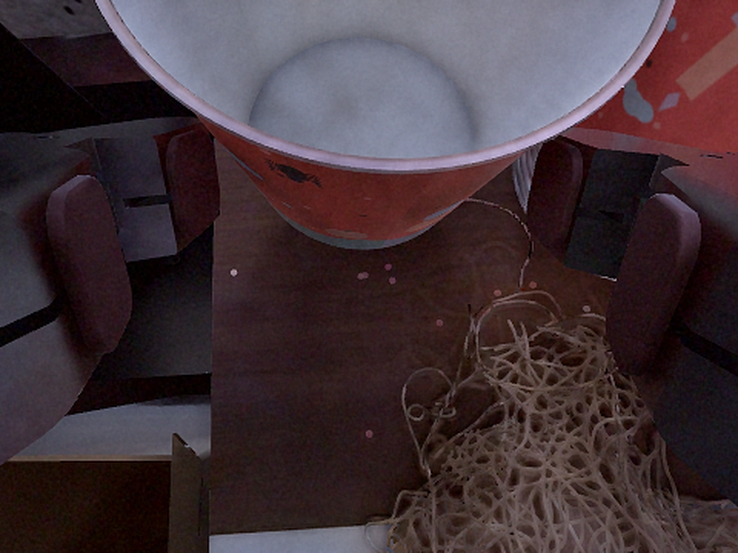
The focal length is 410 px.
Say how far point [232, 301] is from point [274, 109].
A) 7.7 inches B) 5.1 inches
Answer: B)
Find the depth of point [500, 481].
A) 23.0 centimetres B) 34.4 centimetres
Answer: A)
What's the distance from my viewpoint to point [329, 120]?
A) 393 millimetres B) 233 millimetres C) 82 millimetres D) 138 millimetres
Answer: B)
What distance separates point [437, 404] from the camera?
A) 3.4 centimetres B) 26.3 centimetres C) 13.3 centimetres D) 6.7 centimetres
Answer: B)
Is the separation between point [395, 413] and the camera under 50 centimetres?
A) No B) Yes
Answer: B)
